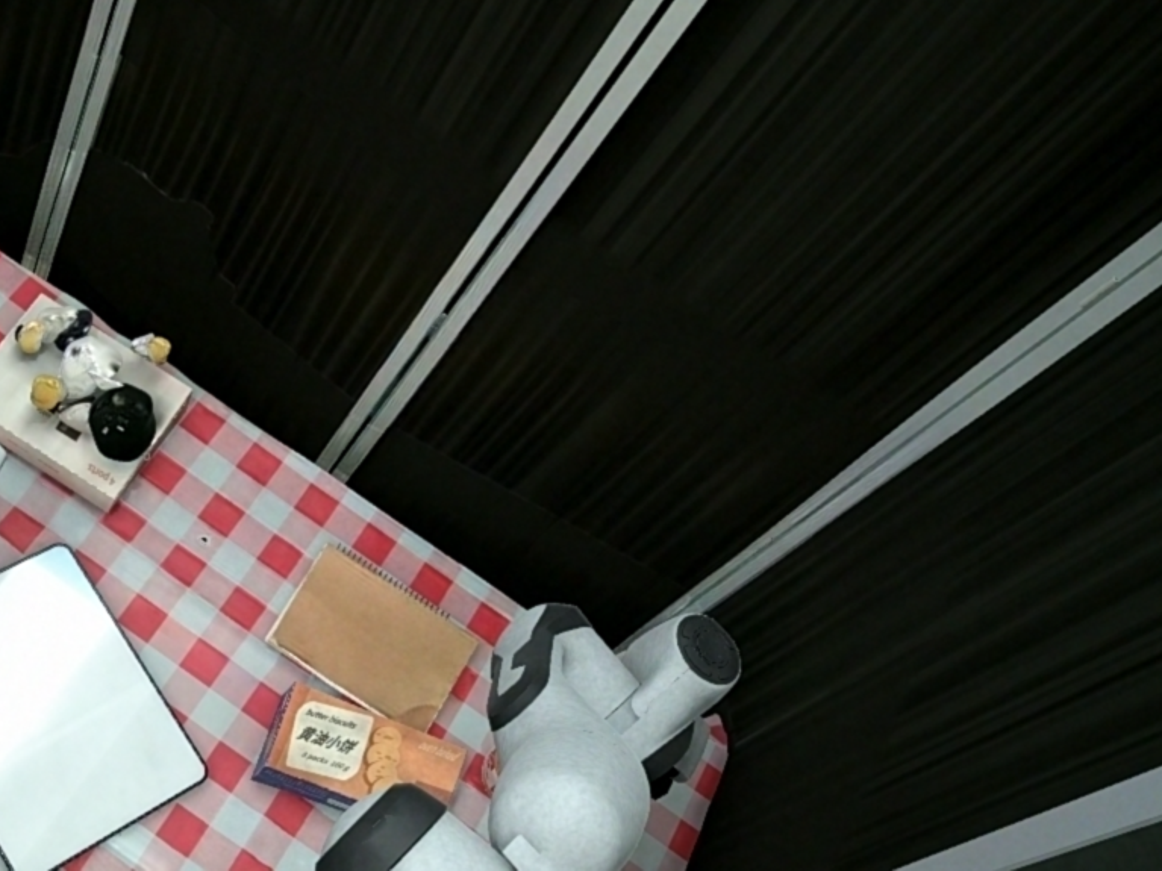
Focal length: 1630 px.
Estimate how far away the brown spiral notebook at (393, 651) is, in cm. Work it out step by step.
True size ≈ 20.8 cm
Edges: (296, 589), (451, 688)
Apparent size = √((451 − 296)² + (688 − 589)²) = 184 px
Distance from the camera = focal length × true size ÷ apparent size = 1630 × 20.8 ÷ 184 = 184.3 cm
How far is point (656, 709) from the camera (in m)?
1.409
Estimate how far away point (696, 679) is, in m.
1.411
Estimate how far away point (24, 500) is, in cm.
177.9
